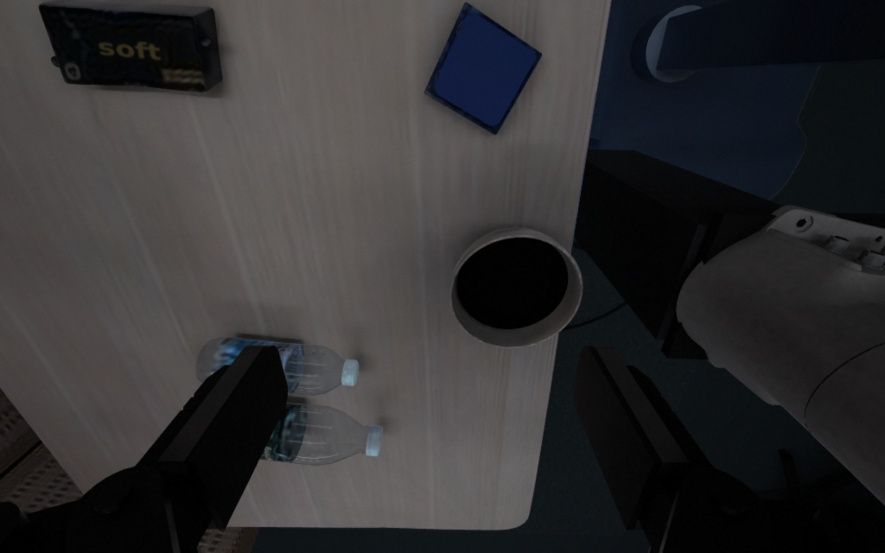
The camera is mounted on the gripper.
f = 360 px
Planning a pinch grasp on the blue block: how wide is it?
2.6 in
Say the depth of the blue block.
10.3 in
